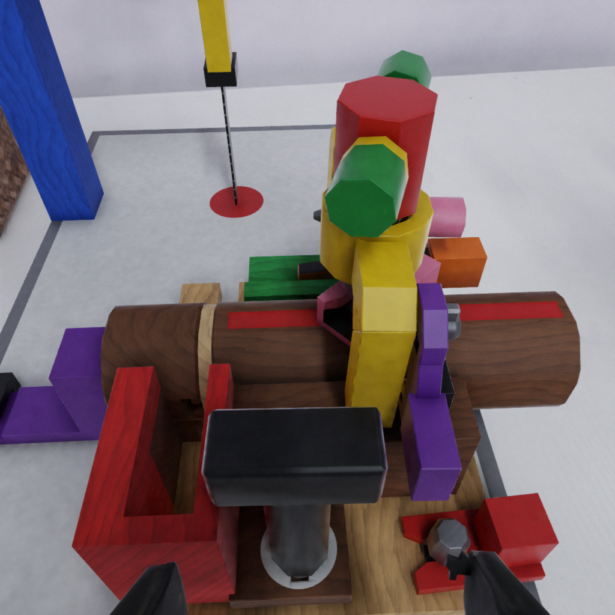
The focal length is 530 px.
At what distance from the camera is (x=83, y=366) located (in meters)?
0.193

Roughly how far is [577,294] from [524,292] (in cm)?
21.7

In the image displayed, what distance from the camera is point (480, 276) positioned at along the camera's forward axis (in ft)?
0.772

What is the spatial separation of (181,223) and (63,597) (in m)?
0.206

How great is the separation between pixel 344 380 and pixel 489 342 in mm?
52

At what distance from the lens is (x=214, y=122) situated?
0.564m

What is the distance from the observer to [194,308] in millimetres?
194

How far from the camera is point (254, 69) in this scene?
636mm

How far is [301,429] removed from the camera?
0.125m

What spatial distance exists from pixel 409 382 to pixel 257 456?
5.1 cm

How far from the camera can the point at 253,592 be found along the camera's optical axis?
165 mm

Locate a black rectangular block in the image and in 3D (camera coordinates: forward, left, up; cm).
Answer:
(266, 471), at (11.8, 0.9, -3.6)

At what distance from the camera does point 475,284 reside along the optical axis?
239 millimetres

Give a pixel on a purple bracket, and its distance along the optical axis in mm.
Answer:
(421, 425), 136 mm

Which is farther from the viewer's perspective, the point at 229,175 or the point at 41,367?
the point at 229,175

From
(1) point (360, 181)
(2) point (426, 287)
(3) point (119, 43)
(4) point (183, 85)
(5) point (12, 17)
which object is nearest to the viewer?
(1) point (360, 181)

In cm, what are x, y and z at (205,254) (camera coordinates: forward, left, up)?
(30.2, 5.8, 3.0)

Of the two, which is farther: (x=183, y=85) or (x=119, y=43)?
(x=183, y=85)

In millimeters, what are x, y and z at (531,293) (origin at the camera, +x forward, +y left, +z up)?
(201, -85, 5)
